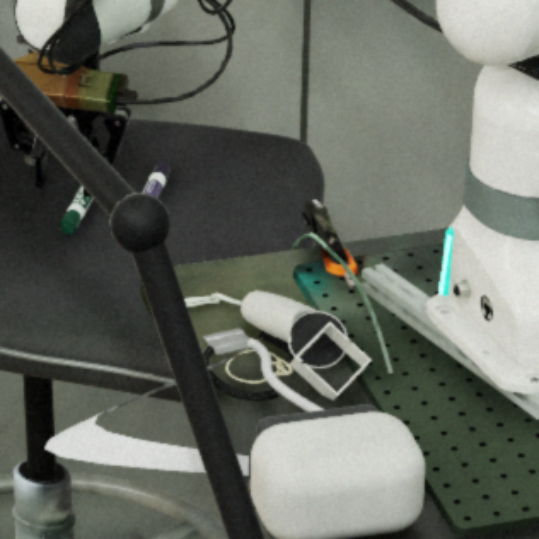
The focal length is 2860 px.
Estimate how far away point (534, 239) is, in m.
2.517
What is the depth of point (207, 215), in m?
3.024
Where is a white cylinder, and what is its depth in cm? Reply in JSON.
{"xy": [292, 323], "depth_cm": 261.4}
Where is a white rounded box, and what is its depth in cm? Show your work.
Position in the image: (362, 464)
Opposite edges: (251, 459), (386, 413)
Apparent size = √((386 - 251)² + (459 - 413)²) = 143 px
Physical size ≈ 12.3 cm
Distance from the camera = focal length · physical size / apparent size = 2860 · 12.3 / 143 = 246.0 cm
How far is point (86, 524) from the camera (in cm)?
363.5
